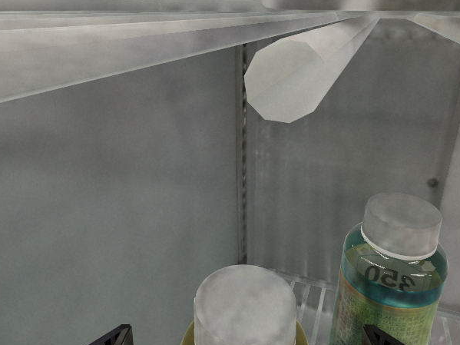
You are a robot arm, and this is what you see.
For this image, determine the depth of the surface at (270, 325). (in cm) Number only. 12.4
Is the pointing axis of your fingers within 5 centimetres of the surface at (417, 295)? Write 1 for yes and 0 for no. 0
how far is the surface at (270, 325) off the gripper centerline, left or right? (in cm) right 0.8
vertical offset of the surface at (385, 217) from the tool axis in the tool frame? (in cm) up 1.0
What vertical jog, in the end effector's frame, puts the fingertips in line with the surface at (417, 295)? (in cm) down 2.7
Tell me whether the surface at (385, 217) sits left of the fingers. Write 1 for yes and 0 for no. 0
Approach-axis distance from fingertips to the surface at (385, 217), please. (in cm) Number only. 7.8
